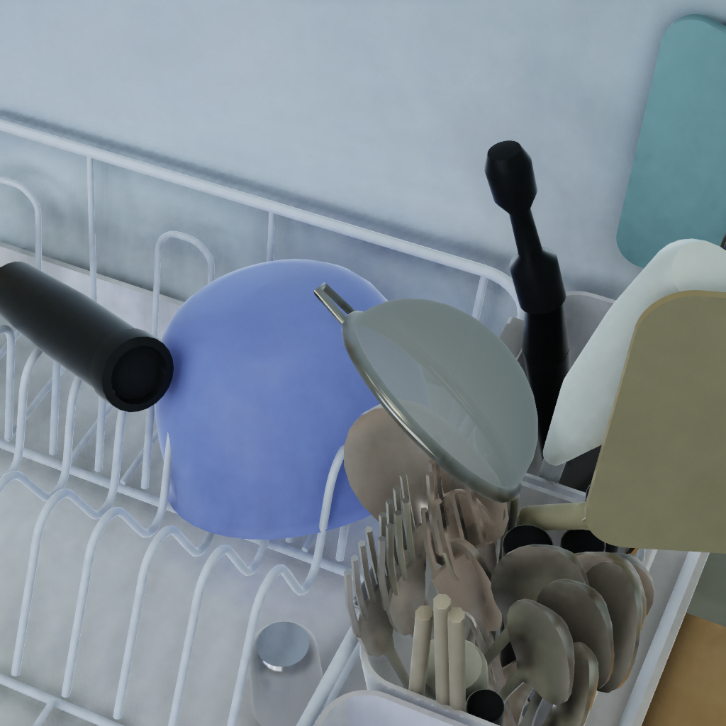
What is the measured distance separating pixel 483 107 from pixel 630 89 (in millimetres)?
62

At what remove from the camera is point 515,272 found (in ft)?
1.959

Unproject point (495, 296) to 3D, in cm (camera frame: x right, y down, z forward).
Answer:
(5.7, -2.9, 70.0)

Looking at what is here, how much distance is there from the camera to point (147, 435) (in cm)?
69.9

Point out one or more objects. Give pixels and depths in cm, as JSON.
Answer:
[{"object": "strainer", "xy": [458, 398], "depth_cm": 50.3}, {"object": "spoon", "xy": [528, 623], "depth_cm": 52.2}, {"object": "fork", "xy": [398, 603], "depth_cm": 55.1}, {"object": "white wire dish rack", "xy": [68, 468], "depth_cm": 69.0}]

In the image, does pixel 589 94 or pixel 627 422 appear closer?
pixel 627 422

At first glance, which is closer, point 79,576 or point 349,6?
point 349,6

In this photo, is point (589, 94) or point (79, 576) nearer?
point (589, 94)

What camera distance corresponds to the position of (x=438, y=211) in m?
0.678

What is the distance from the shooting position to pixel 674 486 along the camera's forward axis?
0.448m

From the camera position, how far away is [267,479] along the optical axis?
63.7cm

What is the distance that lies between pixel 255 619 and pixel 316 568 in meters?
0.061

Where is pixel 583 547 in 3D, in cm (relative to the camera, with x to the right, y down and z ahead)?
(7.3, 6.1, 53.5)

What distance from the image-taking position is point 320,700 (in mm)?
535

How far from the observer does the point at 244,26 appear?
650 millimetres

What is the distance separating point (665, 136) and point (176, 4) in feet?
0.685

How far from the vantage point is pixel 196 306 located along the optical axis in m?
0.661

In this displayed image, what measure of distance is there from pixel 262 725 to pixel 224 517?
8.3 cm
